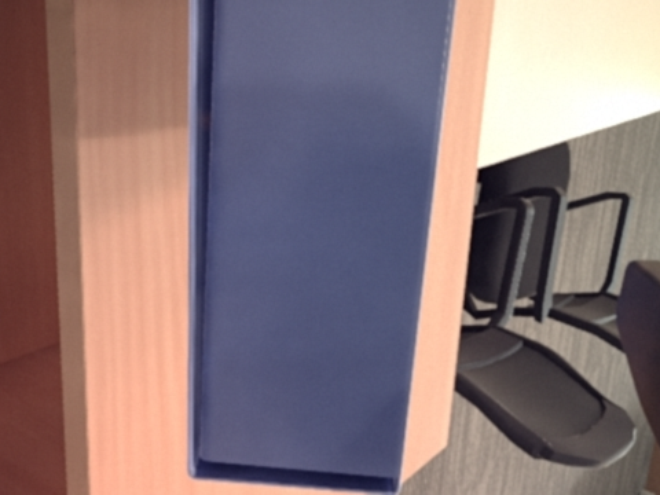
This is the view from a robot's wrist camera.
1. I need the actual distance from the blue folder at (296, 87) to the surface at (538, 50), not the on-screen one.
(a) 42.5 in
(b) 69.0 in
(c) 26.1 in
a
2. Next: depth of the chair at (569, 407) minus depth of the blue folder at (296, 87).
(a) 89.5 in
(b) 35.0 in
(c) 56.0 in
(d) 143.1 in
c
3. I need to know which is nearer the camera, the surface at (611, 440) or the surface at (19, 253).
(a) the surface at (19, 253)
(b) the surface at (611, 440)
a
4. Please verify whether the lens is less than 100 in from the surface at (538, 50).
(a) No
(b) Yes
b
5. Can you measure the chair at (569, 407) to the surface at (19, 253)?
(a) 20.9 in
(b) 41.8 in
b
